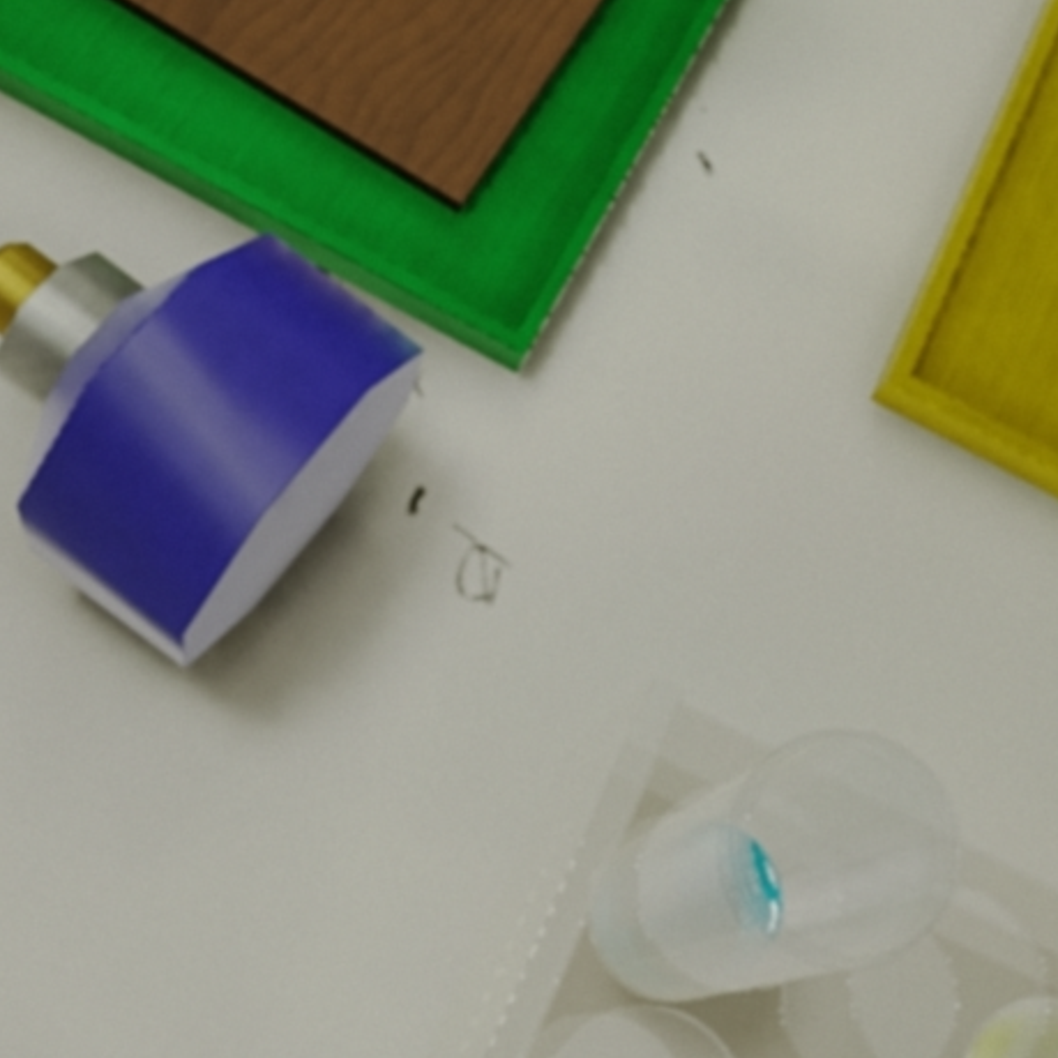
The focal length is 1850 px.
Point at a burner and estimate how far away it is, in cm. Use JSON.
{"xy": [127, 446], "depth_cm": 28.9}
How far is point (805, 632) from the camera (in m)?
0.373
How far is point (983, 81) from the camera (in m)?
0.423
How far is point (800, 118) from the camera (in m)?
0.408
